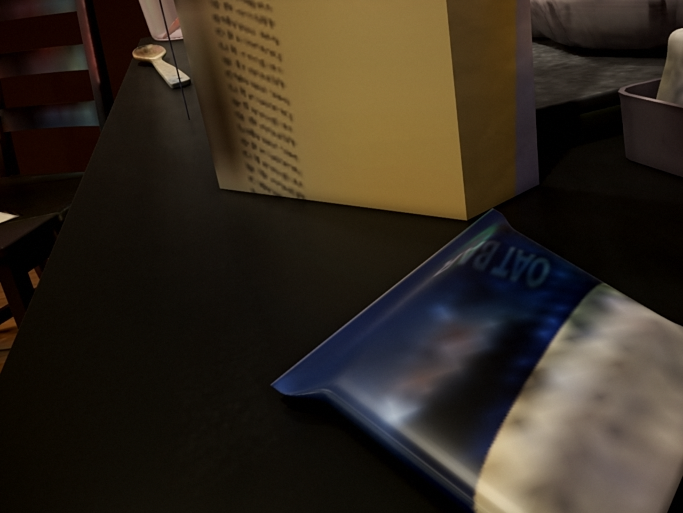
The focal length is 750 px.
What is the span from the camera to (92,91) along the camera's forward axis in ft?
8.470

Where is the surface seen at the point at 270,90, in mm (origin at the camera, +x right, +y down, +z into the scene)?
(-40, -93, 420)

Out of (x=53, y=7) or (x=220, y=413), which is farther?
(x=53, y=7)

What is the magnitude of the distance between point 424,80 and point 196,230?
6.05 inches

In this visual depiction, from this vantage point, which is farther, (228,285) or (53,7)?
(53,7)

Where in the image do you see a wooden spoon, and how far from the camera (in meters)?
(171, 78), 0.880 meters

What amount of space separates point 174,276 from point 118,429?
0.123 m

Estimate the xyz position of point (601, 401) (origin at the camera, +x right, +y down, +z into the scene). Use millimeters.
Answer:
(70, 39, 202)

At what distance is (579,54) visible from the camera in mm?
571

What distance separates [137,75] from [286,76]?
25.57 inches

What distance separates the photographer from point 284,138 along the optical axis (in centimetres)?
42.8

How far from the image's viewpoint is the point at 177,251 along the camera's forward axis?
0.396 m

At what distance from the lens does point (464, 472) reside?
0.625ft

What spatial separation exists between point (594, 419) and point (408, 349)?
65 millimetres

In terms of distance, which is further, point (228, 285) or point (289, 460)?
point (228, 285)

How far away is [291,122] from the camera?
1.377 ft

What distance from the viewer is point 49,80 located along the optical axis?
2.541 metres

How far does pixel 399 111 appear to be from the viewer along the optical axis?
371 millimetres
